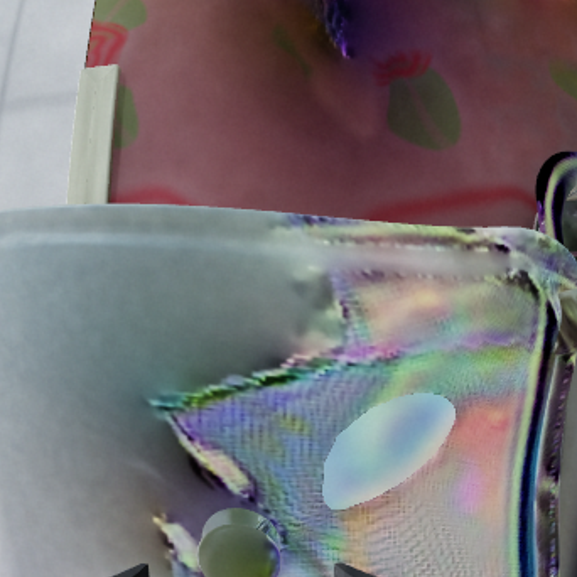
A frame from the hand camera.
The distance of the surface at <280, 223> from the surface at <144, 410> is about 9.2 cm.
Along the optical axis, the surface at <571, 417> is offset behind the surface at <177, 338> by 6.2 cm.
The surface at <523, 481> is at a depth of 19.3 cm.
The z-distance from the camera to the surface at <280, 223> is 18.5 cm.
Measured from the camera, the surface at <70, 206> is 17.8 cm away.
In this image, the depth of the surface at <144, 410> is roughly 17.8 cm.
Measured in 3D, the distance from the surface at <176, 297> to the surface at <177, 338> is 1.6 cm.
